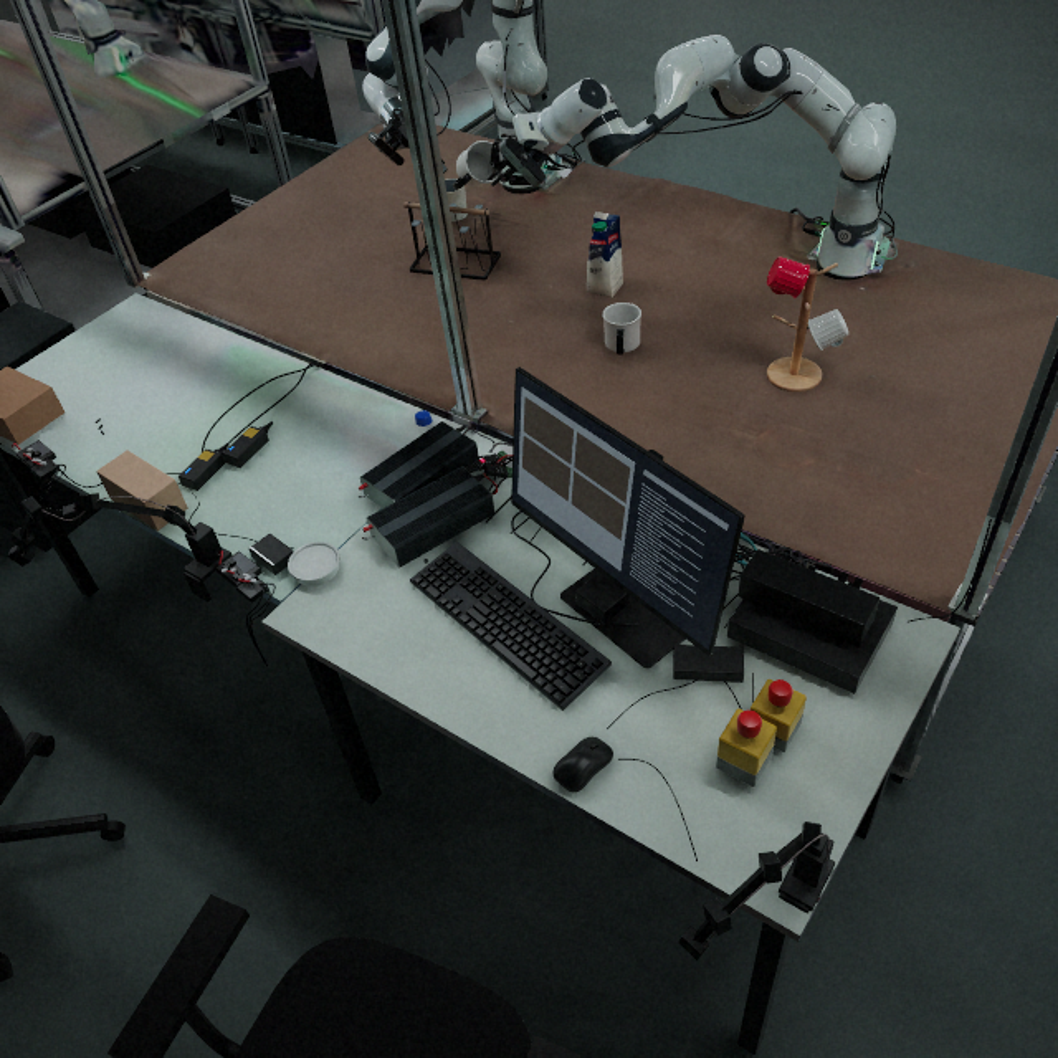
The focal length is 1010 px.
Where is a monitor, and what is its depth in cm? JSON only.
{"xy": [667, 549], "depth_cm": 170.7}
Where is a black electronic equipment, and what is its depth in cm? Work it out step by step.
Location: (853, 627)
Edges: (739, 583), (880, 646)
Apparent size = sqrt((880 - 739)^2 + (646 - 583)^2) = 154 px
Actual size ≈ 26.9 cm
Depth = focal length * actual size / apparent size = 1010 * 26.9 / 154 = 176.4 cm
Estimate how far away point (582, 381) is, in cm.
244.1
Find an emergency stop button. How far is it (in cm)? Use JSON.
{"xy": [752, 736], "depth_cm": 161.6}
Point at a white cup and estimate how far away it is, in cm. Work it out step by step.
Location: (471, 157)
Edges: (467, 148), (480, 186)
Apparent size = sqrt((480 - 467)^2 + (186 - 148)^2) = 40 px
Actual size ≈ 9.4 cm
Depth = focal length * actual size / apparent size = 1010 * 9.4 / 40 = 237.3 cm
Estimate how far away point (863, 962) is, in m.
2.173
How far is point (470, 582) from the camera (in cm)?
200.9
